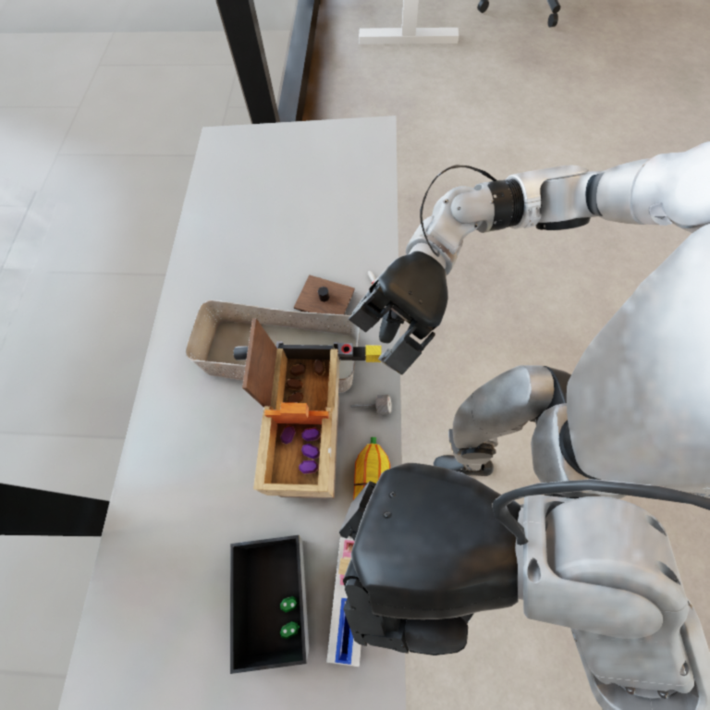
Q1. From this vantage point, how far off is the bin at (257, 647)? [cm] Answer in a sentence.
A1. I'd estimate 50.0 centimetres.

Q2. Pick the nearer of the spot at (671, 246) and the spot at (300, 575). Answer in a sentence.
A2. The spot at (300, 575) sits closer.

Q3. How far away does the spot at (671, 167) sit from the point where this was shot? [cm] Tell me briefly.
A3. 39.1 centimetres from the camera.

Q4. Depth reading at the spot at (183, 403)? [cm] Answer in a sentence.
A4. The spot at (183, 403) sits about 63.4 centimetres away.

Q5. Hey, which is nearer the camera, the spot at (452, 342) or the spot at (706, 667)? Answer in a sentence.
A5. The closer one is the spot at (706, 667).

